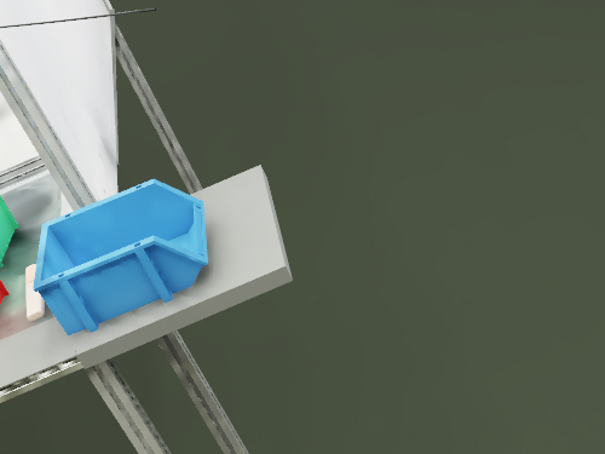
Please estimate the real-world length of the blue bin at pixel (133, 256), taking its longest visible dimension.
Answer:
0.23 metres
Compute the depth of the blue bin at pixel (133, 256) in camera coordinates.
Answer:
1.49 metres
